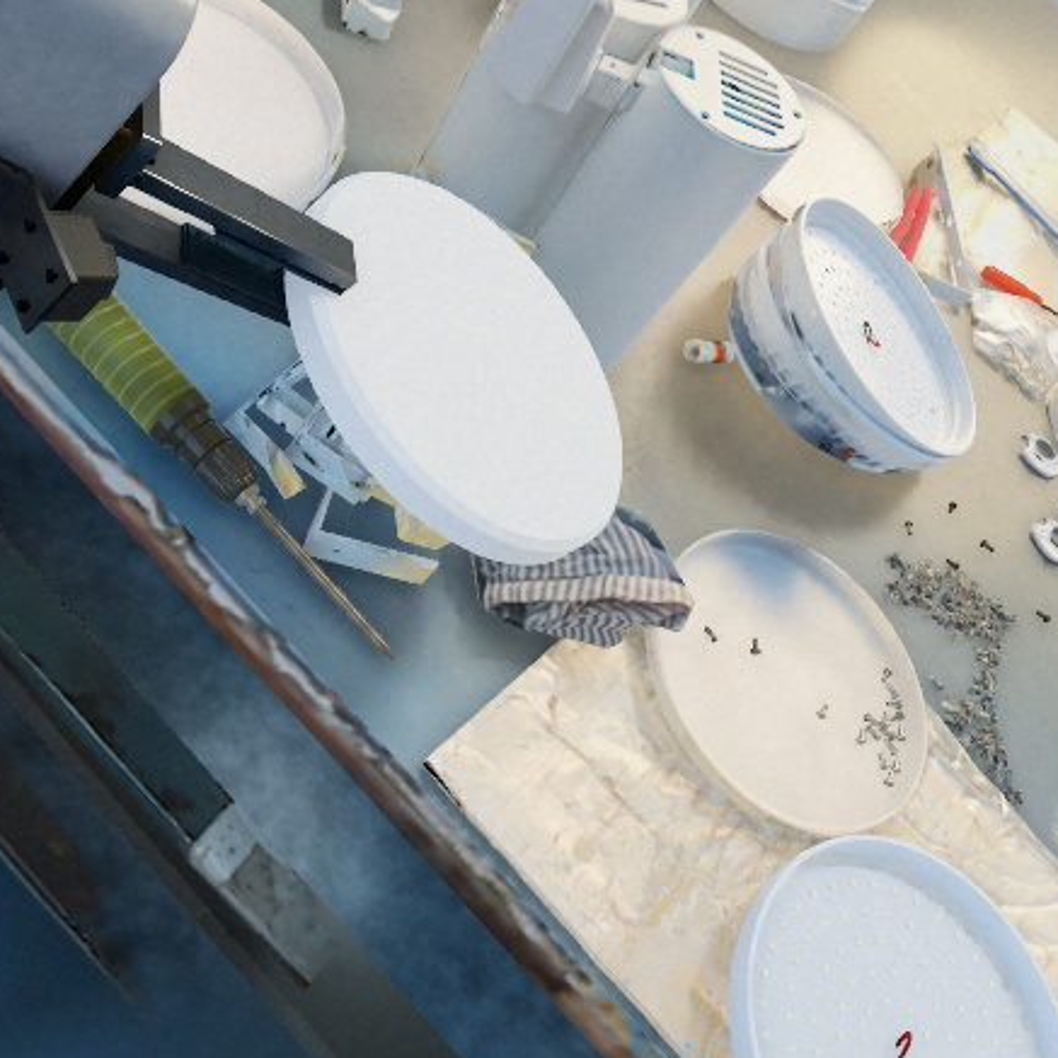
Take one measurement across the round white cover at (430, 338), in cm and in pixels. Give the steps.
Actual size ~ 16.3 cm
Edge pixels: (326, 191), (580, 547)
Size in pixels = sqrt((580 - 326)**2 + (547 - 191)**2) = 437 px
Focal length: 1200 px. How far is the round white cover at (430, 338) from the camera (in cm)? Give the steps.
Distance = focal length * actual size / size in pixels = 1200 * 16.3 / 437 = 44.8 cm
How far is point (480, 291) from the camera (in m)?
0.489
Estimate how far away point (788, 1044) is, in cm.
50.0
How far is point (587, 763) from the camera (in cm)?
54.8
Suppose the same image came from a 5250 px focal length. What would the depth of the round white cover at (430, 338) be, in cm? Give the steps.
Distance = focal length * actual size / size in pixels = 5250 * 16.3 / 437 = 195.8 cm
